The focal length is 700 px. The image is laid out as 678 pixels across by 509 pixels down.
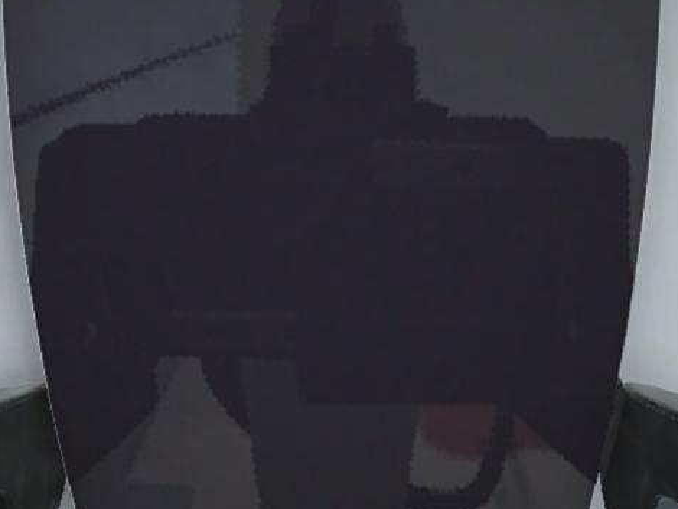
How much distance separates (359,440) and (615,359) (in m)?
0.034

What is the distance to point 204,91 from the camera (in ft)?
0.238

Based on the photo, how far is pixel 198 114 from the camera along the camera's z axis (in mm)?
73

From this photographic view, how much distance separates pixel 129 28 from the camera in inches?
2.77

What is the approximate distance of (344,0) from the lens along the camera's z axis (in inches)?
2.73

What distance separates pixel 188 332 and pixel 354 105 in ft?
0.109

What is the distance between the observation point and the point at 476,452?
8.8cm

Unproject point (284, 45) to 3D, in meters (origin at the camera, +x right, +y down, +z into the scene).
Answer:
(-0.006, -0.022, 0.071)

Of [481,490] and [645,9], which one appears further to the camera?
[481,490]

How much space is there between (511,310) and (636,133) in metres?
0.025

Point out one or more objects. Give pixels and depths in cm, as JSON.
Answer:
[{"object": "black phone", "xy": [349, 454], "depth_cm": 8.8}]

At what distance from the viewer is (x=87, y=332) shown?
0.271ft

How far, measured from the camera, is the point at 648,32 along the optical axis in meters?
0.070

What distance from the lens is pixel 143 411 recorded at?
86 millimetres

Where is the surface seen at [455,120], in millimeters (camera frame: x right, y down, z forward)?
(12, -14, 73)

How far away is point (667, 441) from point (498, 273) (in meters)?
0.028
